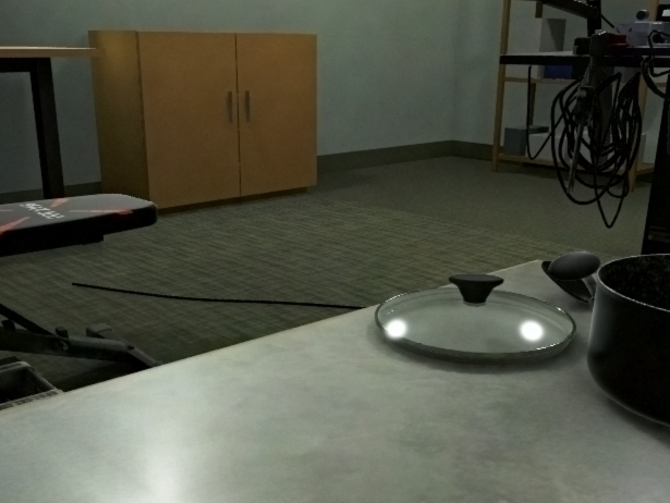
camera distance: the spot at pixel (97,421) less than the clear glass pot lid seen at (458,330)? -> Yes.
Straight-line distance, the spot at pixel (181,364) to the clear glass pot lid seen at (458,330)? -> 299 millimeters.
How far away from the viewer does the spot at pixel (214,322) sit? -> 2237 millimeters.
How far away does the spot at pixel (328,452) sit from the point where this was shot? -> 640 millimeters.
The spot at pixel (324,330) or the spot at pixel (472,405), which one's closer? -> The spot at pixel (472,405).
